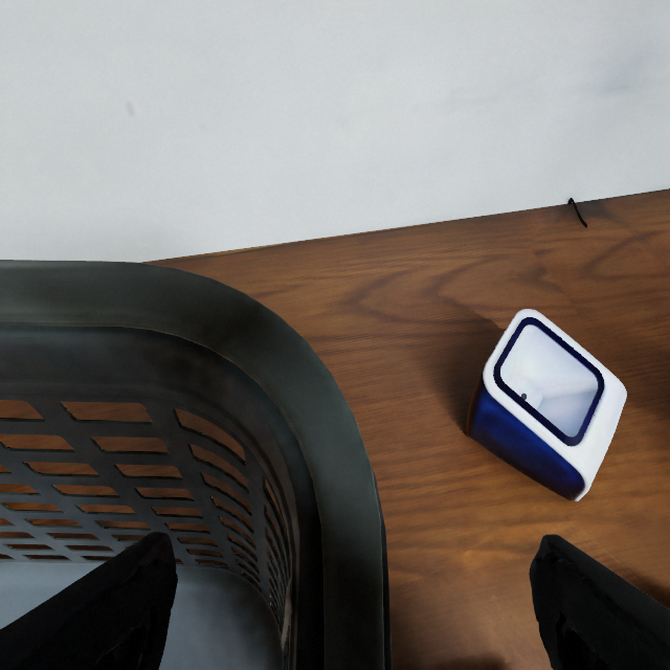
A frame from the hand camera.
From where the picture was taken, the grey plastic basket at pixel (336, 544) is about 8.3 cm away.
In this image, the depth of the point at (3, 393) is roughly 13.8 cm.
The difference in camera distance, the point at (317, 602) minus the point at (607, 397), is -26.1 cm.
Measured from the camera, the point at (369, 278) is 49.3 cm away.
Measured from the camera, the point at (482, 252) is 51.6 cm away.
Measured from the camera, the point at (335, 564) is 8.1 cm away.
